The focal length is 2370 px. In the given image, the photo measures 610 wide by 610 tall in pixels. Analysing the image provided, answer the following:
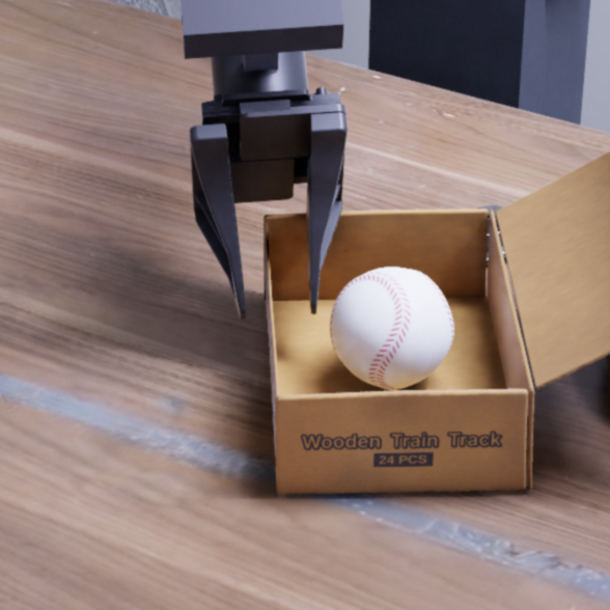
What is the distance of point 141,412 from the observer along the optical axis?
1.38 meters

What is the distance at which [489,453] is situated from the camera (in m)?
1.31

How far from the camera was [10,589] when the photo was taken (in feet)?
4.09

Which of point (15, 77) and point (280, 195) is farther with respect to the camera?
point (15, 77)

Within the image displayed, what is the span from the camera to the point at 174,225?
1.56 meters

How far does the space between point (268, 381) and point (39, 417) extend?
138 millimetres

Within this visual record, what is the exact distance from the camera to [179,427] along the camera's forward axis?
1.37 m

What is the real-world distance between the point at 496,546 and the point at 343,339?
0.16 meters

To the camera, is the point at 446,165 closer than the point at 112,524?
No

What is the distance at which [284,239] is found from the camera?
1.46m

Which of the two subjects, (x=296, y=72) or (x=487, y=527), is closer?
(x=487, y=527)

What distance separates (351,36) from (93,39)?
41.71 inches

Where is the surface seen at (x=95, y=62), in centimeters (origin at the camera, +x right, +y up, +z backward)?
(-15.5, 18.0, -176.1)

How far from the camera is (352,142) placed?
5.450 feet

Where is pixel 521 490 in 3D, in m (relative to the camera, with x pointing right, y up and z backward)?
(0.121, -0.103, -1.325)

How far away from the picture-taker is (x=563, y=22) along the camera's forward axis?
1.99 meters

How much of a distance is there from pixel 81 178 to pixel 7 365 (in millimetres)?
228
